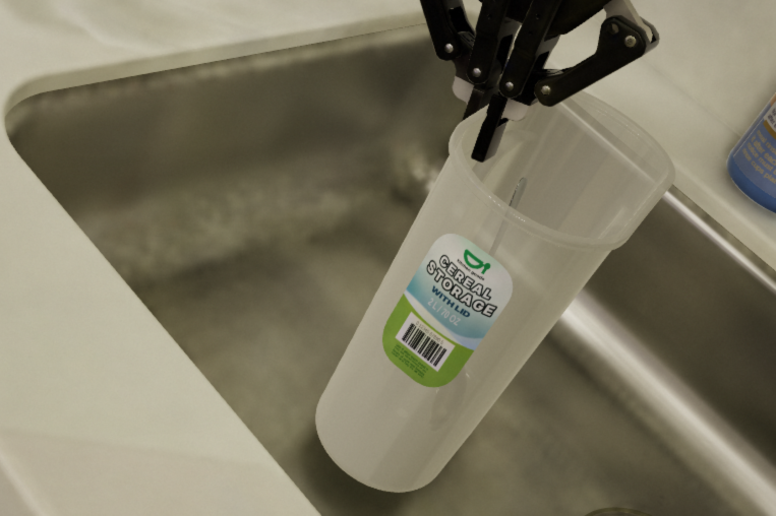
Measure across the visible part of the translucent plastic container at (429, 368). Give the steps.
Real size ≈ 24.9 cm
Edges: (325, 450), (607, 102)
Size in the image = √((607 − 325)² + (450 − 102)²) = 448 px
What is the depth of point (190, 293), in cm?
76.5
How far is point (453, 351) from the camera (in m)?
0.610
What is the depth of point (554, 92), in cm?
60.3
